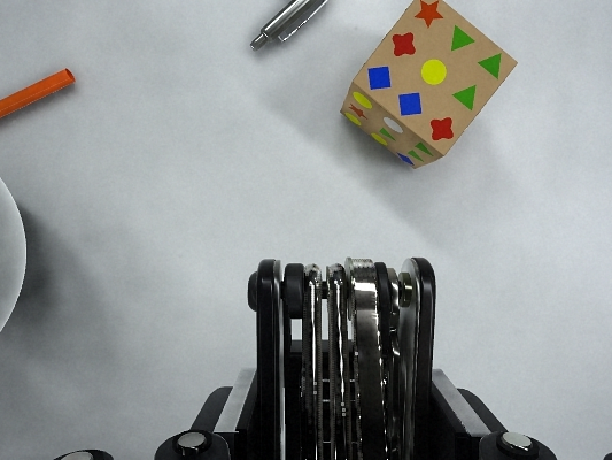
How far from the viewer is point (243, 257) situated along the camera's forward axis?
24.6 cm

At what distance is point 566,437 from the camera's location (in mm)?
249

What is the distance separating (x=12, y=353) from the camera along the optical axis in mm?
248

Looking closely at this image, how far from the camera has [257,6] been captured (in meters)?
0.241

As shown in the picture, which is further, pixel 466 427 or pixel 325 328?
pixel 325 328

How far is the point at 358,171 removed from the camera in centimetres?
24.4

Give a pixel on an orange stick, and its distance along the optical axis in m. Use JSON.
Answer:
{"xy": [40, 86], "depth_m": 0.235}

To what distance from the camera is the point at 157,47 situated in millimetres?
242

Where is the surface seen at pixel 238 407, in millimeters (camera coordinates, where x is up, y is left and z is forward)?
(-39, 15, 93)

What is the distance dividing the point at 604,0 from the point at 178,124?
0.823 ft

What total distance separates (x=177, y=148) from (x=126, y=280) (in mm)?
80

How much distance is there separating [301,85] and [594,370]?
0.236 m

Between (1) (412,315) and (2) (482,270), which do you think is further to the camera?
(2) (482,270)

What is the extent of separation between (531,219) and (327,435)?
19.8 centimetres

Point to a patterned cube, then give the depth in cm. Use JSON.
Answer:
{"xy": [450, 84], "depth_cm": 18.8}

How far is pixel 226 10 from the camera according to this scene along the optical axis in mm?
241

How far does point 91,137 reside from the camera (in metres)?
0.244

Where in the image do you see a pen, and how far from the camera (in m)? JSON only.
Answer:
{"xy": [269, 29], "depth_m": 0.232}

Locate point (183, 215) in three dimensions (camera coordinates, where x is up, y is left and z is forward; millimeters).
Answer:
(8, 70, 245)

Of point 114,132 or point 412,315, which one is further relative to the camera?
point 114,132
